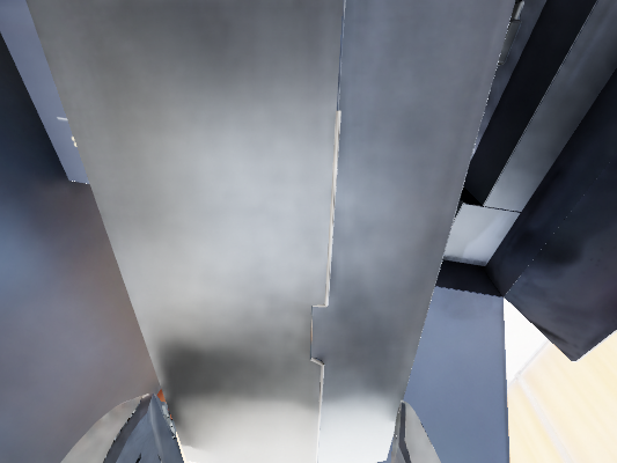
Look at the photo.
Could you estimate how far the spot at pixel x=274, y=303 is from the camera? approximately 6.8 cm
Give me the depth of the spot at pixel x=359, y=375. approximately 8.2 cm
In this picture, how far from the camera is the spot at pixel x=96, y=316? approximately 17.1 cm
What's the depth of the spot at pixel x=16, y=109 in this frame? approximately 13.3 cm
